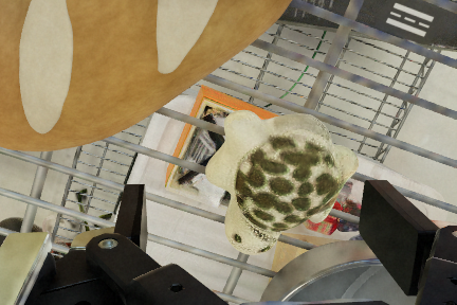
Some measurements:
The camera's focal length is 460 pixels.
How far is it from the fingertips to the spot at pixel (316, 10) in centimetres? Round it.

Approx. 8 cm

Would you say the spot at pixel (335, 175) is left or right of the gripper?

Right

fingertips to the spot at pixel (335, 175), forward component along the approach axis only in centimetres? Round it.

Approx. 1 cm

